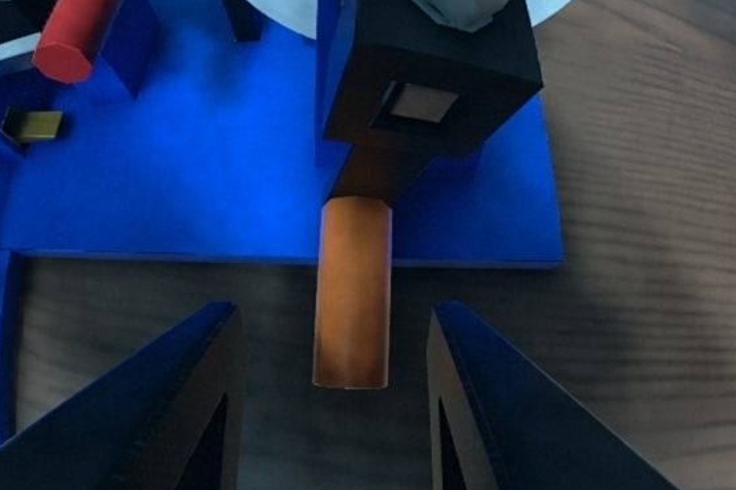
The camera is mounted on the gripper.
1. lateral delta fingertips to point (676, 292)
Right 10.6 cm.
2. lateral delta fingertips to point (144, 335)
Left 5.7 cm.
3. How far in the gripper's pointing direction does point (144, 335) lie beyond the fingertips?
1.8 cm.
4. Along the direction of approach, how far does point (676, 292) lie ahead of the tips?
2.7 cm.
